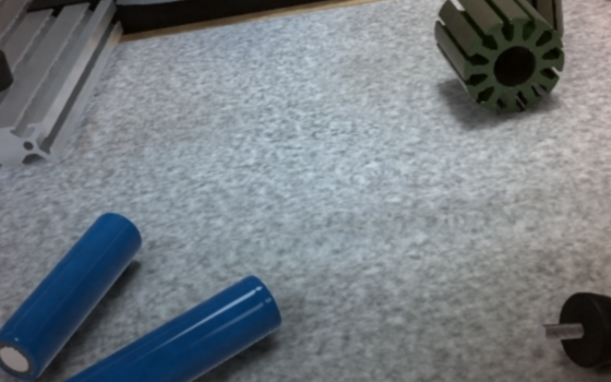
### Is the stator at <471, 45> less than 20 centimeters from the camera?
No

### Guess how far the small black knob at <606, 324> is from the lens. No need to be exact. Reply in plain English.
Its depth is about 26 centimeters.

### what is distance of the surface at <126, 6> to the camera
No need to be exact. Reply in plain English.
It's roughly 54 centimeters from the lens.

### Quick one: depth of the surface at <166, 347>? No need to be exact. Reply in plain English.
About 29 centimeters from the camera.

### Estimate how far from the lens the surface at <63, 24> is. No need to be exact. Reply in plain English.
The camera is 52 centimeters from the surface at <63, 24>.

### what depth is the surface at <3, 63> at
No need to be exact. Reply in plain English.
Roughly 46 centimeters.

### How much farther from the camera is the surface at <94, 22> than the surface at <126, 247>? No need to be exact. Reply in plain English.
Just about 17 centimeters.

### Range to the surface at <477, 27>? No need to be exact. Reply in plain English.
Roughly 40 centimeters.

